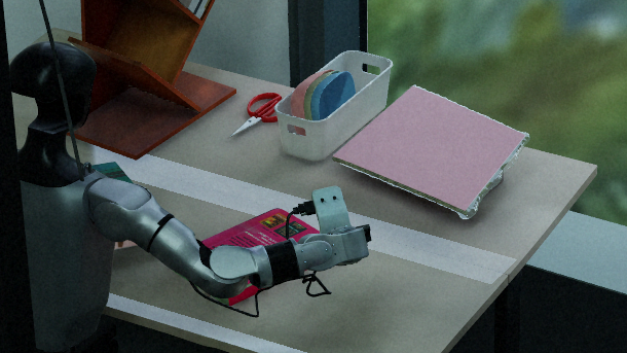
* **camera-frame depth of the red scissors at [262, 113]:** 4.54 m
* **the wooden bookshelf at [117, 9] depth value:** 4.51 m
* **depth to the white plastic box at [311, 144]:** 4.37 m
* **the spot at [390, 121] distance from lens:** 4.39 m
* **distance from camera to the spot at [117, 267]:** 4.11 m
